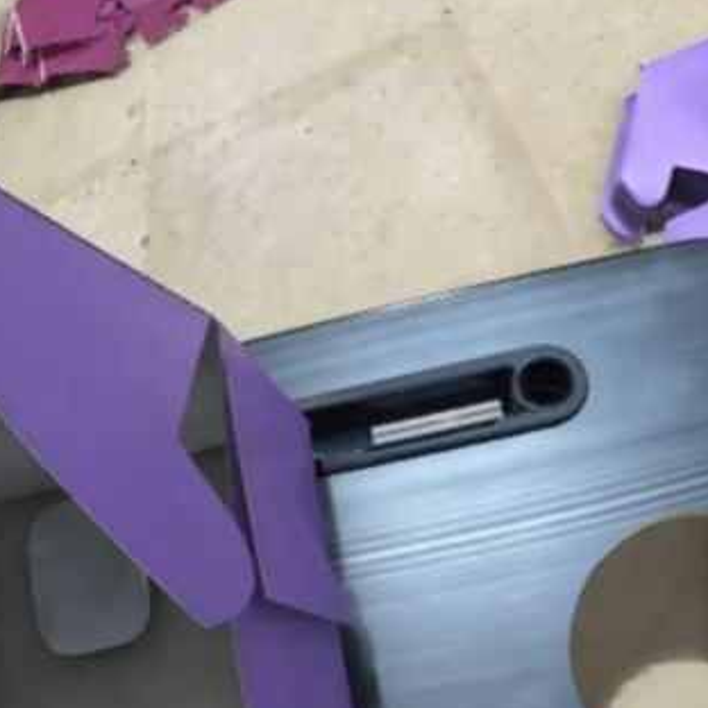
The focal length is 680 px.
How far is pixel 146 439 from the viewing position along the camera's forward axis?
0.121m

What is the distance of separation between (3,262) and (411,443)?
16.4 centimetres

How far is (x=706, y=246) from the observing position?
238 millimetres

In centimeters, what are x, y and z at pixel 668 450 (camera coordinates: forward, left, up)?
(21.0, -10.5, -3.2)

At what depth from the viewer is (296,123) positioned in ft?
1.998

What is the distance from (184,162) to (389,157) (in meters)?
0.217

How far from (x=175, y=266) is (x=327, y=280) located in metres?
0.152

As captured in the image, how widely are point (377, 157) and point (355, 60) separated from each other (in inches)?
5.52

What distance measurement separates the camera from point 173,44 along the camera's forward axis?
75.3 cm

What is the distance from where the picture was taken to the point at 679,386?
0.715ft

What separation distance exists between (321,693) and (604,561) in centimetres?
25.3

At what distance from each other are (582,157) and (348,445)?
34.0 centimetres

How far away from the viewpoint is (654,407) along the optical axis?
217 millimetres

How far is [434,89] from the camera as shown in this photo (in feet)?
1.871

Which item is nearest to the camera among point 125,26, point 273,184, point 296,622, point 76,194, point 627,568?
point 296,622

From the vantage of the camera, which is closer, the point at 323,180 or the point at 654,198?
the point at 654,198

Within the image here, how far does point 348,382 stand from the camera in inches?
9.93

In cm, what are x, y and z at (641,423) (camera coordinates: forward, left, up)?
(21.6, -9.7, -2.3)

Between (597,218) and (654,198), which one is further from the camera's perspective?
(597,218)

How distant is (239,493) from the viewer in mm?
161

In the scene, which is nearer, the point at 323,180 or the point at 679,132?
the point at 679,132

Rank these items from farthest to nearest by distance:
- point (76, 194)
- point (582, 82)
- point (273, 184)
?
1. point (76, 194)
2. point (273, 184)
3. point (582, 82)

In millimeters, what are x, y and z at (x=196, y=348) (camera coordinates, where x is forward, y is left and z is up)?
(162, 38, 1)
